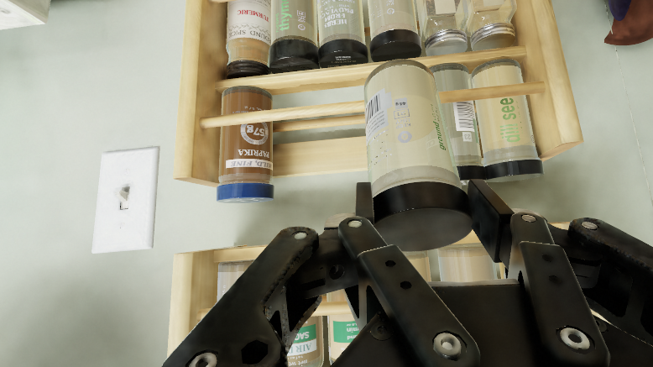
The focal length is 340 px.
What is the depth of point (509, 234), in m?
0.12
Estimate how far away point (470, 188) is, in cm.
16.0
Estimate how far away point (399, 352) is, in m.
0.07
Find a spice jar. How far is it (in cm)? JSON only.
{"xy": [399, 130], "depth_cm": 17.2}
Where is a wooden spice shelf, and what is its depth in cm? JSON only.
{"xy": [199, 159], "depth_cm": 28.7}
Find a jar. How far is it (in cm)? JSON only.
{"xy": [507, 126], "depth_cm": 28.6}
